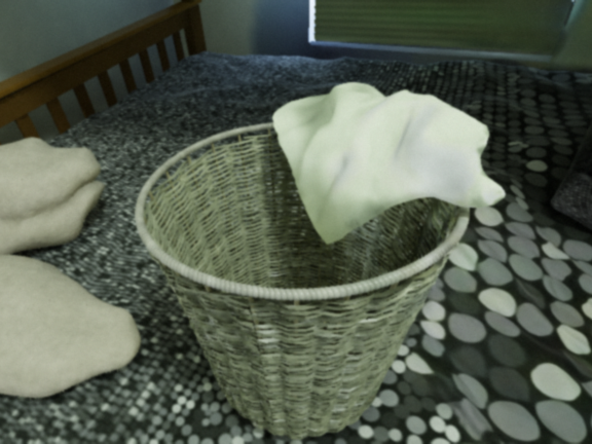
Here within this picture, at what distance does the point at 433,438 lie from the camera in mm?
426

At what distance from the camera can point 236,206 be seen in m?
0.453

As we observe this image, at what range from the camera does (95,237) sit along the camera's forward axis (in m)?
0.691

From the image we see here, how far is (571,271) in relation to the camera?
1.989ft

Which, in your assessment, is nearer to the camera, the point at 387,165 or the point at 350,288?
the point at 350,288

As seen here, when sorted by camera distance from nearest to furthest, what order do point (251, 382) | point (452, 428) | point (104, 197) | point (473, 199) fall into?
point (473, 199)
point (251, 382)
point (452, 428)
point (104, 197)

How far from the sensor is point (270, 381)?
0.322 metres

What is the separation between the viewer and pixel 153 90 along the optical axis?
121.8cm

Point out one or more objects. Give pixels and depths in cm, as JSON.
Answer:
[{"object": "cloth", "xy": [365, 139], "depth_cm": 32.7}, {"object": "wicker basket", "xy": [360, 332], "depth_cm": 27.7}]

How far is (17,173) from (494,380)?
75.8 cm

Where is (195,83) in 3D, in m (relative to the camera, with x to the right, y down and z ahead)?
(-0.334, -0.459, 1.236)

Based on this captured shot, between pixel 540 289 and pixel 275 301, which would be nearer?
pixel 275 301

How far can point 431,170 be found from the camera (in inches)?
10.79

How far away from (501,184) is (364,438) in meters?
0.517

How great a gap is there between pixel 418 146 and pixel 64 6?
127.9cm

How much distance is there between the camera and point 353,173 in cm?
32.4

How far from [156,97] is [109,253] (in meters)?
0.680

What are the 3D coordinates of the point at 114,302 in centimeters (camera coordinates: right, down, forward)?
(-29.3, 13.0, 58.8)
